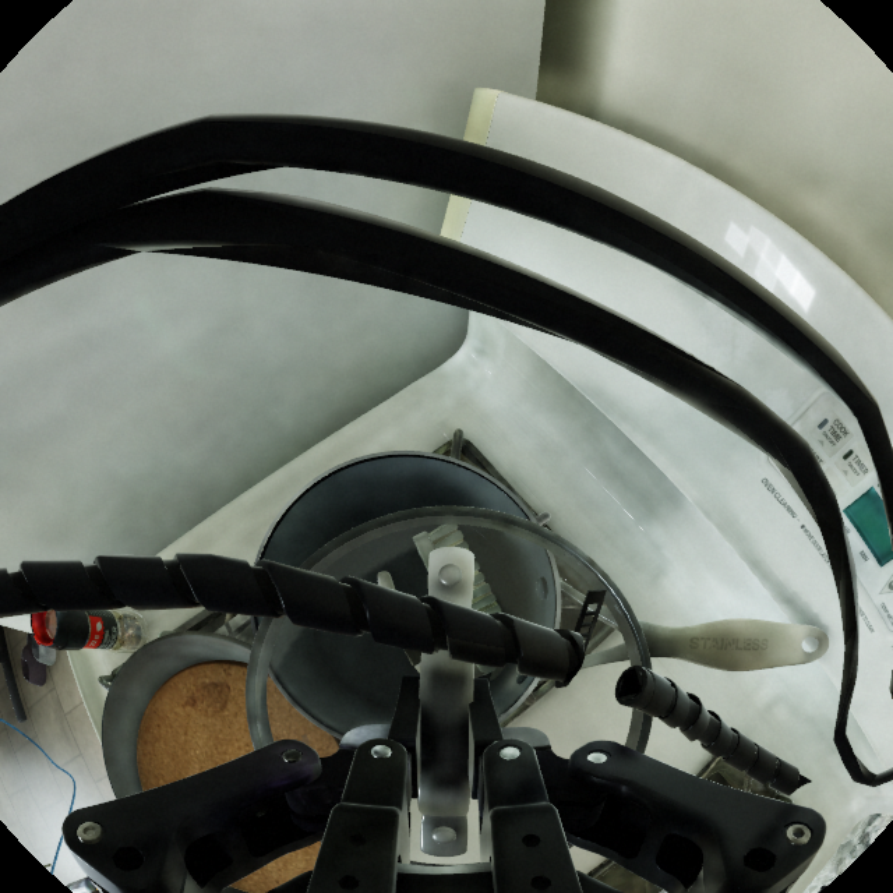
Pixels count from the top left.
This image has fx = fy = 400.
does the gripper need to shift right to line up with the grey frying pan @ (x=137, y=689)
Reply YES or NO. NO
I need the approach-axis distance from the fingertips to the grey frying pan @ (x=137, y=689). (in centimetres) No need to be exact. 9 cm from the fingertips.
